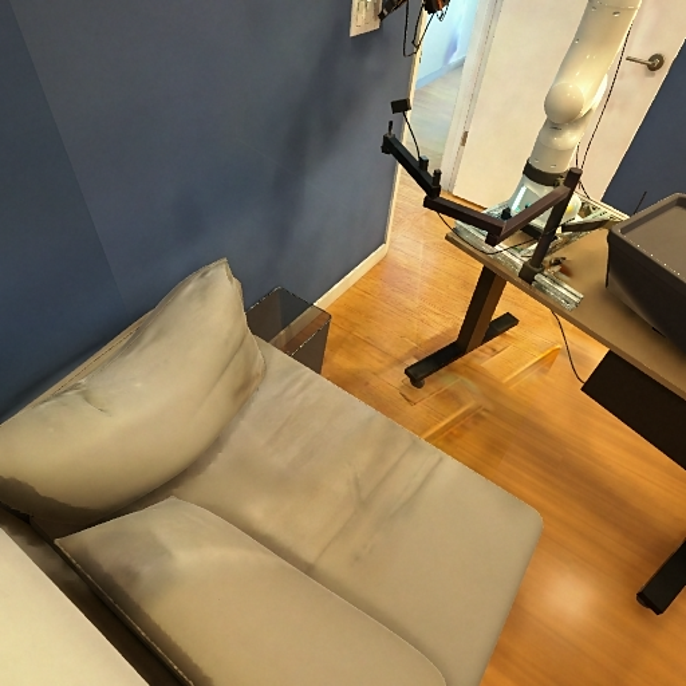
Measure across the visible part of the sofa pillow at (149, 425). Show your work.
Actual size: about 30.1 cm
Endpoints: (102, 365), (184, 470)
Size in the image = sqrt((184 - 102)^2 + (470 - 365)^2) = 133 px
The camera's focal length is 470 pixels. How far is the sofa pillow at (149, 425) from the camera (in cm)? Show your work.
Distance = focal length * actual size / size in the image = 470 * 30.1 / 133 = 106.4 cm
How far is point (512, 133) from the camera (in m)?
2.553
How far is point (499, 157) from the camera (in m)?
2.671
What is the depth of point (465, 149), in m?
2.763
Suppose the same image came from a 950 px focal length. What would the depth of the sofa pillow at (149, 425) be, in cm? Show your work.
Distance = focal length * actual size / size in the image = 950 * 30.1 / 133 = 215.0 cm
